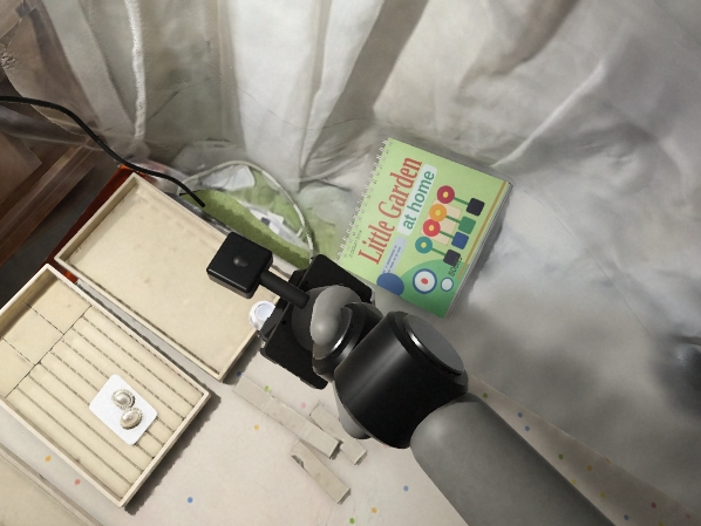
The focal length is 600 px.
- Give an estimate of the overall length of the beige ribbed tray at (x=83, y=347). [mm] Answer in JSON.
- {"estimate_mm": 230}
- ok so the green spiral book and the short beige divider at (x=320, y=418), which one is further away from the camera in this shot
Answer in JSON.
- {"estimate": "green spiral book"}
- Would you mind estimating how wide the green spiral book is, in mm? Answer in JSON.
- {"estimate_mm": 162}
